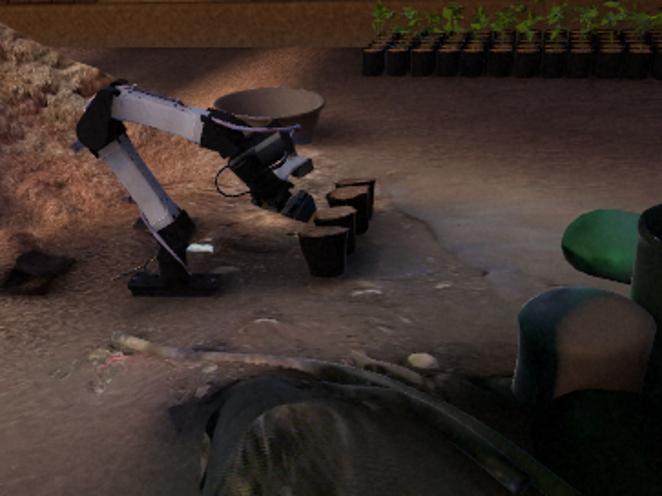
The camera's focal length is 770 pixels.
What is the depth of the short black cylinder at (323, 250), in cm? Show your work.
True size ≈ 10.9 cm
Opposite edges: (323, 226), (323, 276)
Size in the image = 276 − 226 = 50 px
Distance from the camera = focal length × true size ÷ size in the image = 770 × 10.9 ÷ 50 = 167.9 cm
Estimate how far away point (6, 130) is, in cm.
216.6
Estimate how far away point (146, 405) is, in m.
1.28
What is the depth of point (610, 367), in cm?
101.2
